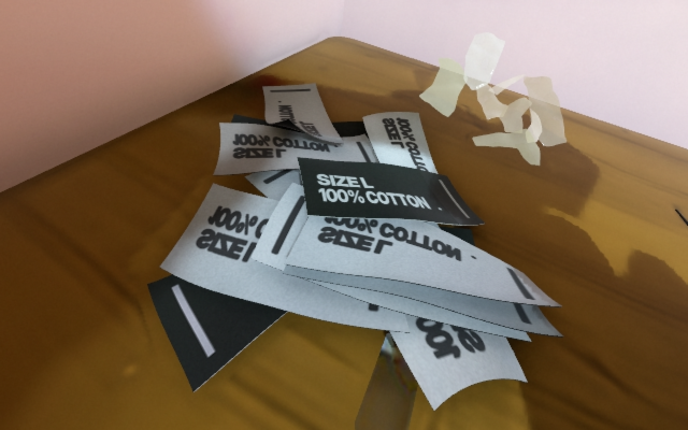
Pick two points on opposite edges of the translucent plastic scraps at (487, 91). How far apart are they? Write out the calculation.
Actual size ≈ 11.5 cm
Edge pixels: (447, 58), (554, 145)
Apparent size = sqrt((554 - 447)^2 + (145 - 58)^2) = 138 px
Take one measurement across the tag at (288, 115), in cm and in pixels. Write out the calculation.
Actual size ≈ 4.3 cm
Edge pixels: (265, 117), (326, 113)
Apparent size = sqrt((326 - 265)^2 + (117 - 113)^2) = 61 px
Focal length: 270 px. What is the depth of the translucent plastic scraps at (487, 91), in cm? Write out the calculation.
Distance = focal length * actual size / apparent size = 270 * 11.5 / 138 = 22.5 cm
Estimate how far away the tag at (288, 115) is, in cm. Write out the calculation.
Distance = focal length * actual size / apparent size = 270 * 4.3 / 61 = 19.0 cm
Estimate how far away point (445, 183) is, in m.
0.156
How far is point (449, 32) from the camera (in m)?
0.277
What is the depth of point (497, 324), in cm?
8.5
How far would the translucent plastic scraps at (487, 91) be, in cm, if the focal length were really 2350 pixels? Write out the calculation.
Distance = focal length * actual size / apparent size = 2350 * 11.5 / 138 = 195.8 cm
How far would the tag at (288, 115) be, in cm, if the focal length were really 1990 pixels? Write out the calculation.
Distance = focal length * actual size / apparent size = 1990 * 4.3 / 61 = 140.3 cm
